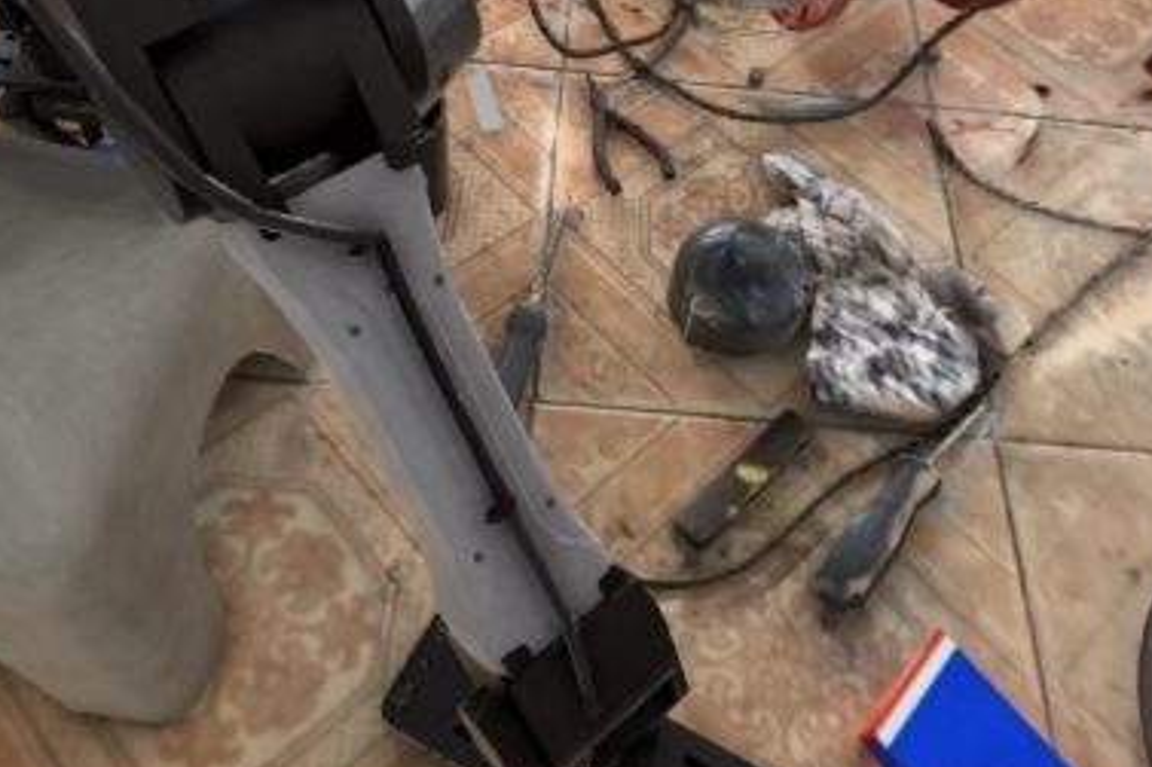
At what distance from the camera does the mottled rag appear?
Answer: 67.5 cm.
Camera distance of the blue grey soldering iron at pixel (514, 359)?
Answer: 62.4 cm.
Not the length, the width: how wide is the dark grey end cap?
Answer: 9.0 cm.
